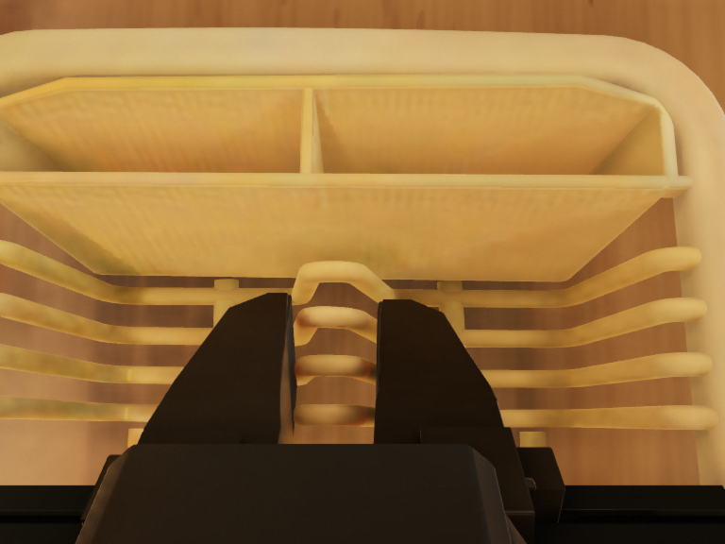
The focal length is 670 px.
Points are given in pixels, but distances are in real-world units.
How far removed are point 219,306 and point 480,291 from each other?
5.5 cm

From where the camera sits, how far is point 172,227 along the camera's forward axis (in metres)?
0.118

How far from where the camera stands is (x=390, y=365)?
94 millimetres

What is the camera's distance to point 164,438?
0.262 ft

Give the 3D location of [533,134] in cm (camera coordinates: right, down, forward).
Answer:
(3.1, -2.4, 11.9)

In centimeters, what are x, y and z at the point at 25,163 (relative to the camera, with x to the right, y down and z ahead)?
(-5.9, -1.9, 11.7)

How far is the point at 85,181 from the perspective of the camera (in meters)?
0.104

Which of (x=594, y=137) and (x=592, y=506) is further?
(x=594, y=137)

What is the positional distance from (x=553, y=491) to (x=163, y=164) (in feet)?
0.300

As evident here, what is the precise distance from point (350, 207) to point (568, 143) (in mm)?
42

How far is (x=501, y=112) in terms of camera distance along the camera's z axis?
11.3 cm

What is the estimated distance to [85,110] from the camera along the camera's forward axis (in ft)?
0.369

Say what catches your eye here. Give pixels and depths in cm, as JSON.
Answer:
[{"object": "yellow dish rack", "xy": [571, 116], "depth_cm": 11.4}]

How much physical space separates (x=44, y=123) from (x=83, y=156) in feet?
0.039

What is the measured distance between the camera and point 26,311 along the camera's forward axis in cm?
10.7

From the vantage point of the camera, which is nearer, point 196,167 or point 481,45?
point 481,45

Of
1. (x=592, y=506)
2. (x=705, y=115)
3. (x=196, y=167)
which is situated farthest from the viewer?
(x=196, y=167)

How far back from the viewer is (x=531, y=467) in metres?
0.081
